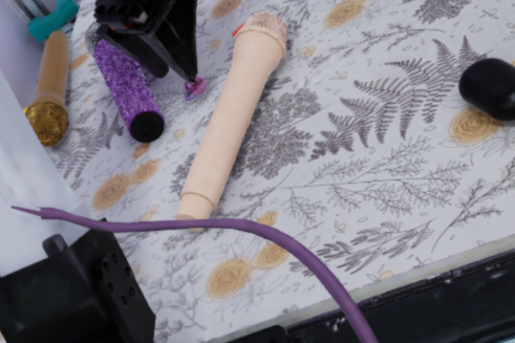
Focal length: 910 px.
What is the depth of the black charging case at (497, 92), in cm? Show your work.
Actual size ≈ 4.1 cm
Opposite edges: (486, 114), (513, 65)
Apparent size = √((513 - 486)² + (114 - 65)²) = 56 px
Depth = focal length × actual size / apparent size = 910 × 4.1 / 56 = 66.6 cm
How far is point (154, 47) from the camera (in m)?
0.84
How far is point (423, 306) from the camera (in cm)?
58.1
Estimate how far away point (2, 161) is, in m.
0.54
